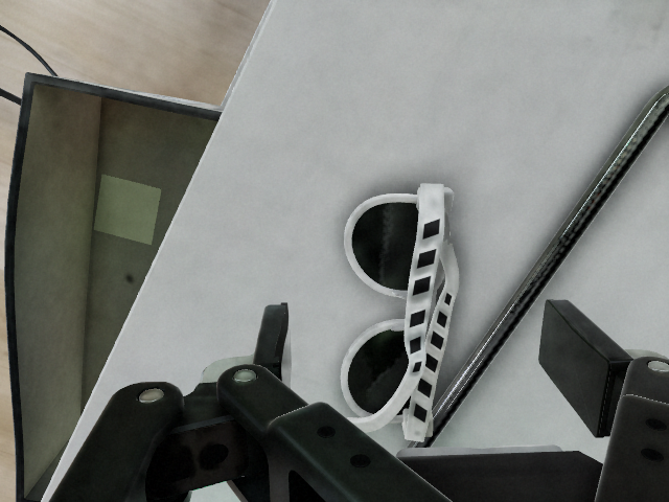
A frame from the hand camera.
> The gripper must shift which way to line up with the note @ [117, 198], left or right?
A. left
B. right
A. left
> Relative to the gripper, how far over to the left or right is the surface at [526, 407]?
A. 0.08 m right
B. 0.08 m left
A. 0.08 m right
> which direction should the robot hand go, and how much, to face the surface at [356, 83] straight on
A. 0.01 m left, then 0.07 m up
B. 0.01 m left, then 0.07 m down
A. 0.01 m left, then 0.07 m up
